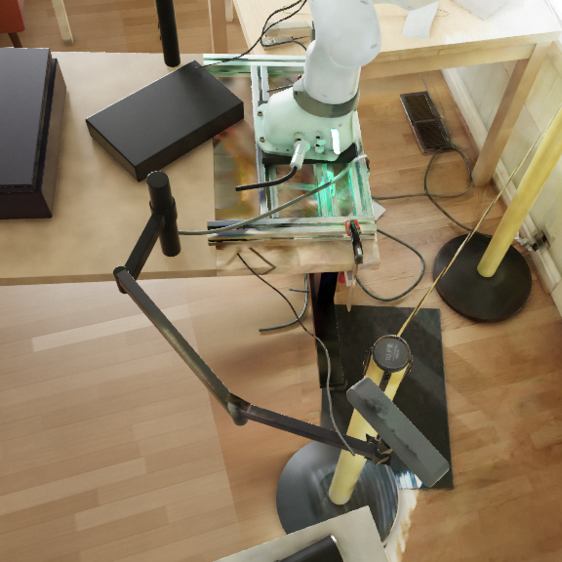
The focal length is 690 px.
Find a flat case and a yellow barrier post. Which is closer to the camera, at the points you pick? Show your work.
Flat case: at (175, 117), depth ≈ 148.3 cm
Yellow barrier post: at (491, 290), depth ≈ 234.9 cm
Compare the depths: 148.3 < 234.9
Closer: flat case
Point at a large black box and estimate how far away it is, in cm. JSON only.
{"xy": [14, 205], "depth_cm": 132.5}
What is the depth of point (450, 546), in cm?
195.9
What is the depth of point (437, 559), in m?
1.94
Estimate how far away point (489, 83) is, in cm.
259.8
